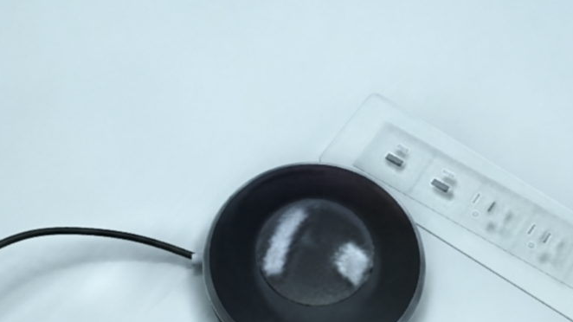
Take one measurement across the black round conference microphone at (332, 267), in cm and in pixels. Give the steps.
True span ≈ 13.6 cm
Endpoints: (202, 267), (425, 267)
Span in the image = 425 - 202 = 223 px
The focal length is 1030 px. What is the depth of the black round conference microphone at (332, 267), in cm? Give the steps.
Distance = focal length * true span / span in the image = 1030 * 13.6 / 223 = 62.8 cm
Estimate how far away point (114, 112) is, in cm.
72.3
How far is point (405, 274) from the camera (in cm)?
62.6
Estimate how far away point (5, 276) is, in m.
0.654
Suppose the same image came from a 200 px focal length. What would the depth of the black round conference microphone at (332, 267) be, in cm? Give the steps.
Distance = focal length * true span / span in the image = 200 * 13.6 / 223 = 12.2 cm
